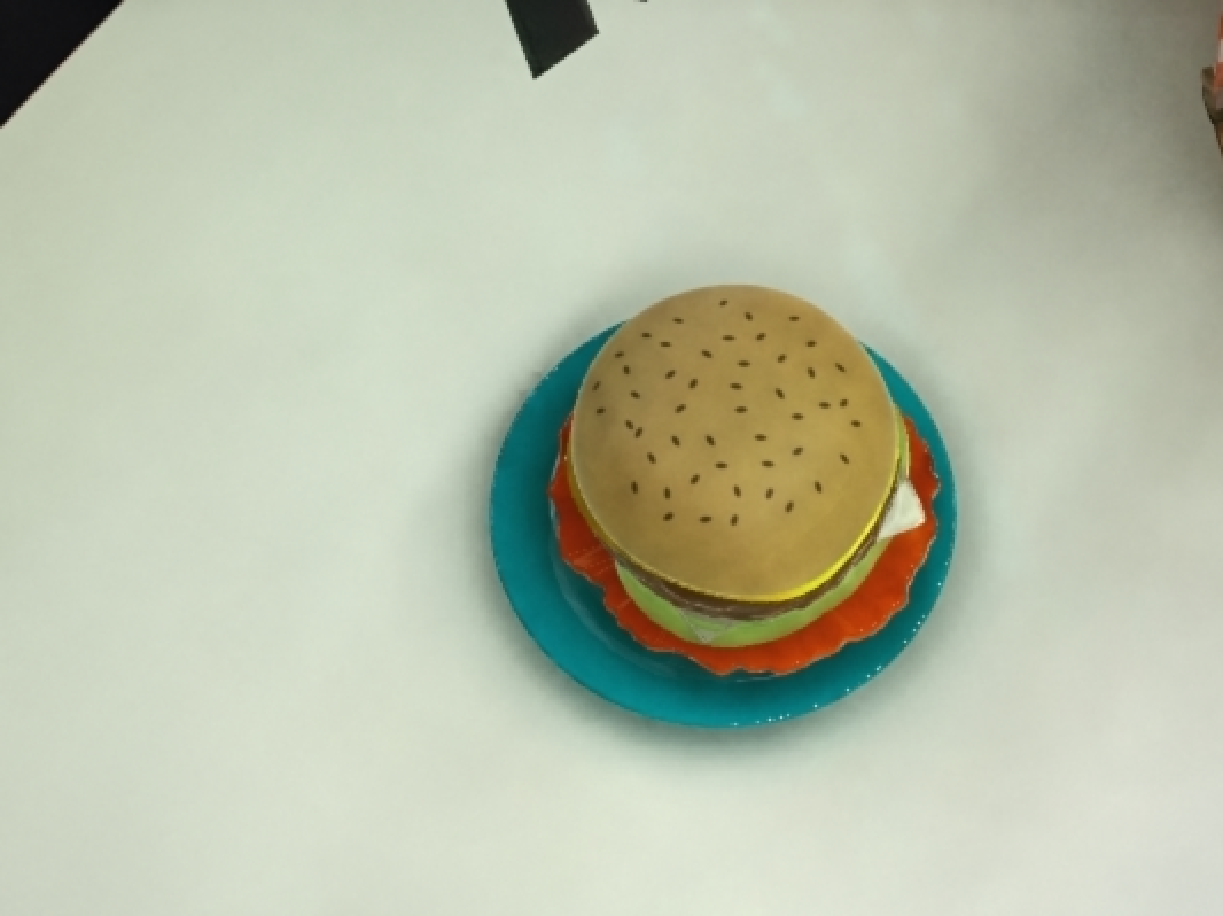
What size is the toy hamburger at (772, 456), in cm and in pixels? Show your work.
Physical span: about 6.5 cm
Endpoints: (590, 365), (878, 509)
Apparent span = sqrt((878 - 590)^2 + (509 - 365)^2) = 322 px
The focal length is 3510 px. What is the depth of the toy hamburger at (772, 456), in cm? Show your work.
Distance = focal length * physical span / apparent span = 3510 * 6.5 / 322 = 70.9 cm
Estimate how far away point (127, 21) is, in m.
0.812
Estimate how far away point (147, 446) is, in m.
0.774
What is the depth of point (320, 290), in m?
0.785
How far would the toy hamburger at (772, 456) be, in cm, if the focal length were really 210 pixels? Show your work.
Distance = focal length * physical span / apparent span = 210 * 6.5 / 322 = 4.2 cm
